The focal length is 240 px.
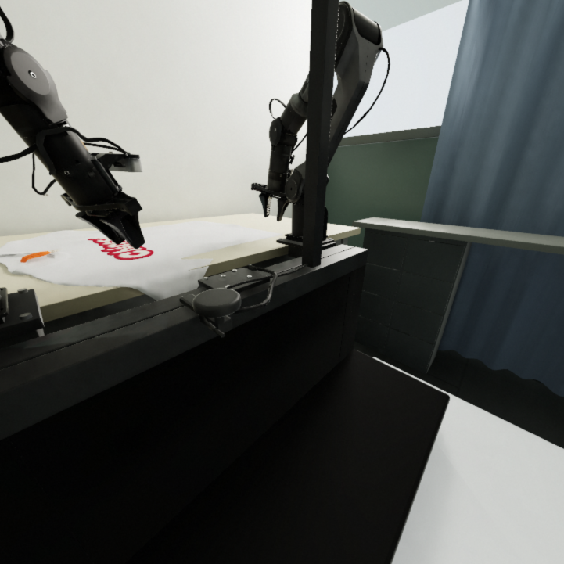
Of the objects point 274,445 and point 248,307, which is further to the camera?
point 274,445

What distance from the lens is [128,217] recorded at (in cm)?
40.8

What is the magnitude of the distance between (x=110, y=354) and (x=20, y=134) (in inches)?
11.72

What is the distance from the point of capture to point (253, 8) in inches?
44.21

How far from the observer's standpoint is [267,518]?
0.375 m

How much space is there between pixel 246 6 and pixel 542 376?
224.6cm

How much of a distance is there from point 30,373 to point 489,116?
1580mm

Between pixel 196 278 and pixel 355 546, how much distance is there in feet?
1.678

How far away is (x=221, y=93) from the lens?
3.677ft

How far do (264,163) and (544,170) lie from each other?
4.181ft

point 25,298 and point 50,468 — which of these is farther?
point 25,298

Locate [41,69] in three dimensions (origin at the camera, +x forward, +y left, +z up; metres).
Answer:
(0.291, 0.283, 0.250)

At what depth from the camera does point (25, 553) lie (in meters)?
0.241

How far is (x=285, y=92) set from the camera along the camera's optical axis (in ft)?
4.489

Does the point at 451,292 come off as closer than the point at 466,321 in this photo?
Yes

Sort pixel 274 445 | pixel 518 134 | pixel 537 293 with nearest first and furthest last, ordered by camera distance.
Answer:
pixel 274 445 < pixel 518 134 < pixel 537 293

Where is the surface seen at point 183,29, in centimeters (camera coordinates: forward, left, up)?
(95.4, 38.6, 99.2)

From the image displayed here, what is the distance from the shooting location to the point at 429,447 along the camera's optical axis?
0.474m

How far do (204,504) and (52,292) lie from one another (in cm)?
42.5

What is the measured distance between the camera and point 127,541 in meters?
0.327

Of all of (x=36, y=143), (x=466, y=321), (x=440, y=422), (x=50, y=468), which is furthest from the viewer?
(x=466, y=321)

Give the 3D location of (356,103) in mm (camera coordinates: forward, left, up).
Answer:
(461, -146, 348)

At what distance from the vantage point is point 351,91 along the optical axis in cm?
44.2
